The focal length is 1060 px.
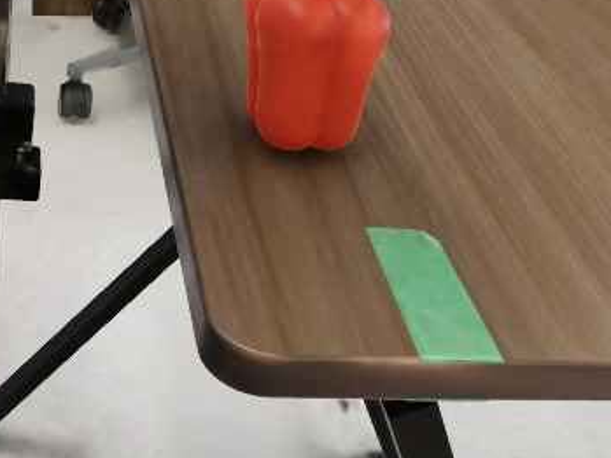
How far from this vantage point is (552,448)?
1.34 meters

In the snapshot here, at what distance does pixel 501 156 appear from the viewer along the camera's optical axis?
15.74 inches

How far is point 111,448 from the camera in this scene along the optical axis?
1.18m

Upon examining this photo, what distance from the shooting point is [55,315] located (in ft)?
4.38

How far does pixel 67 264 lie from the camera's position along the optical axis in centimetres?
142.5

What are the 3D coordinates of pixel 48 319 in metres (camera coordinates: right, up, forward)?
(-0.323, -0.112, 1.327)

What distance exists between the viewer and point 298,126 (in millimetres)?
355

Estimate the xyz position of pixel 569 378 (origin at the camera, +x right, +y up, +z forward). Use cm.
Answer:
(7.5, -4.2, 30.7)

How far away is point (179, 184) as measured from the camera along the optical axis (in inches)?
13.26

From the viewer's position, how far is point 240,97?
1.297 ft

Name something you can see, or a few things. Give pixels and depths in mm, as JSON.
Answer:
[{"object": "red bell pepper", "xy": [321, 35], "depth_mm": 335}]
